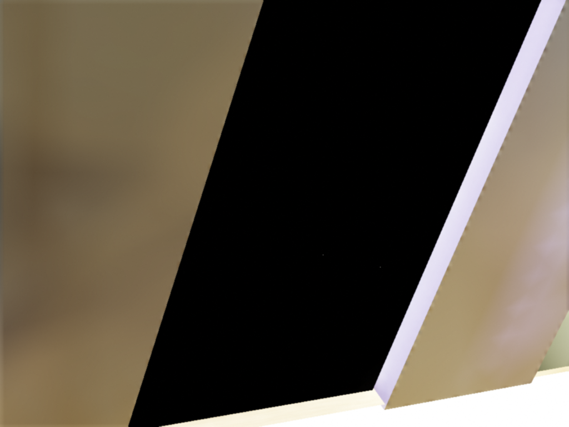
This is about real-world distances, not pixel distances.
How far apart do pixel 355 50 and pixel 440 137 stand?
0.51 m

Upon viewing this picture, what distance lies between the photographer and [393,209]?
15.089 ft

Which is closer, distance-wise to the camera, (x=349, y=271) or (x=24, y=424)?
(x=24, y=424)

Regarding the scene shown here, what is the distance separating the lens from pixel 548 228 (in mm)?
4904

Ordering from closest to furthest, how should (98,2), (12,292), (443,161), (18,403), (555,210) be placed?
(98,2), (12,292), (18,403), (443,161), (555,210)

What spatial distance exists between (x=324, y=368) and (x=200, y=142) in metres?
1.25

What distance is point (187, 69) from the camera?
3761 millimetres

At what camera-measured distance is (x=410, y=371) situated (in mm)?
5051

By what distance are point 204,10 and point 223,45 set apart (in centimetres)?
12.7

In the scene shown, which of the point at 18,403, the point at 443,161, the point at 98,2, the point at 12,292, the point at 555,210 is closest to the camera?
the point at 98,2

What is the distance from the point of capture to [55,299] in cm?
405.3

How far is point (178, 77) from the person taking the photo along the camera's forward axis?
3764 millimetres

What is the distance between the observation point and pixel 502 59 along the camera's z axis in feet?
14.43

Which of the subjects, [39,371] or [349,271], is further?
[349,271]

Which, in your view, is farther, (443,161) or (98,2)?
(443,161)

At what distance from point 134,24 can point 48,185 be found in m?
0.47

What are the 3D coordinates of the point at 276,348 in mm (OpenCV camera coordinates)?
(-24, 408, 4764)

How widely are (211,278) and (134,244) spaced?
0.41 m

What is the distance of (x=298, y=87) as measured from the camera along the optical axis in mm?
4086

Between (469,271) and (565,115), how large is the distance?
0.59m

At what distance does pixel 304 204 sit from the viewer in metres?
4.40

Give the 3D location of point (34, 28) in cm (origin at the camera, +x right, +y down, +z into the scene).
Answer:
(-54.9, -40.7, 346.7)

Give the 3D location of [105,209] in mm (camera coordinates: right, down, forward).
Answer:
(-445, -10, 3931)
